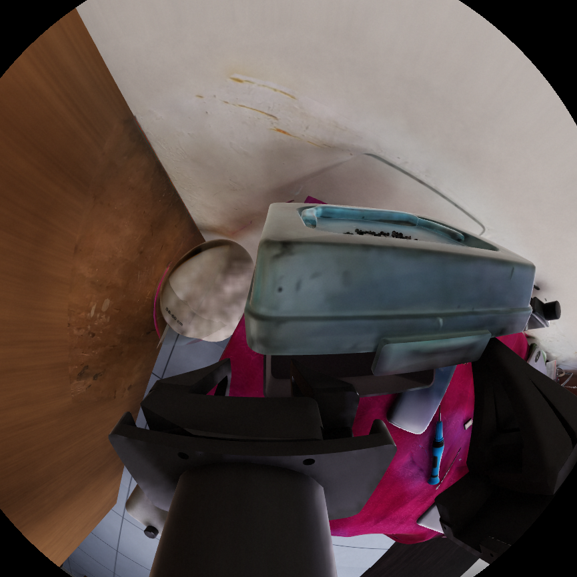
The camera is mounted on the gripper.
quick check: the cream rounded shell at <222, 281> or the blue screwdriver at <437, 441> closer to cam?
the blue screwdriver
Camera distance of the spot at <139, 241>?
~36.7 cm
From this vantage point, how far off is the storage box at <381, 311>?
~7.3 cm
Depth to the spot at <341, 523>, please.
~19.9 cm
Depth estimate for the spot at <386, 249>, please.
~6.7 cm
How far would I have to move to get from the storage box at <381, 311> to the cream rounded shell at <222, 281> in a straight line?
~40.9 cm
